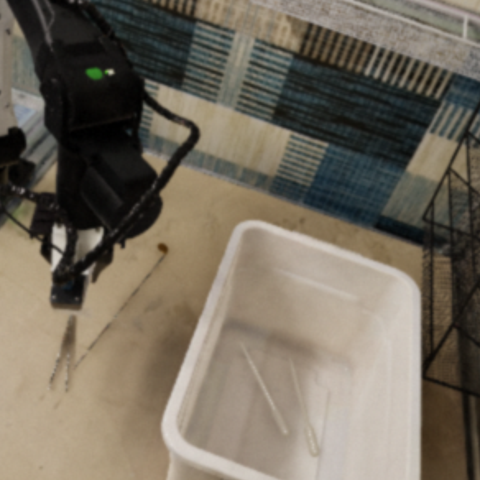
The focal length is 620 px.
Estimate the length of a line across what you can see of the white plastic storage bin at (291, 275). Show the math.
True span ≈ 23.7 cm
Opposite edges: (185, 354), (420, 443)
Span in the image = √((420 - 185)² + (443 - 354)²) = 251 px
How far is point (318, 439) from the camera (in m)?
0.75
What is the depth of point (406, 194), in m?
1.11
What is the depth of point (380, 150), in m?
1.07
